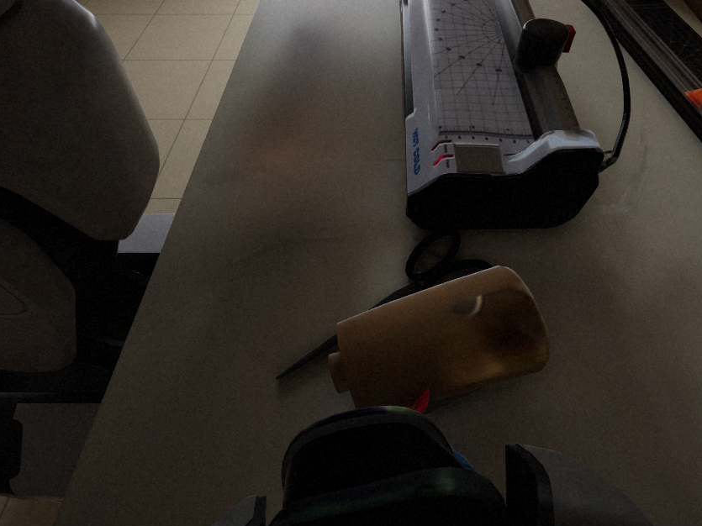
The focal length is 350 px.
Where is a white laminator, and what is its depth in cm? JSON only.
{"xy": [503, 155], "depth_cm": 25.1}
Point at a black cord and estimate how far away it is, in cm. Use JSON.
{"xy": [626, 87], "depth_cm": 31.0}
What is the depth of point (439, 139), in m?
0.259
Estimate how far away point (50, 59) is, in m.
0.244
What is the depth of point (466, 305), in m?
0.192
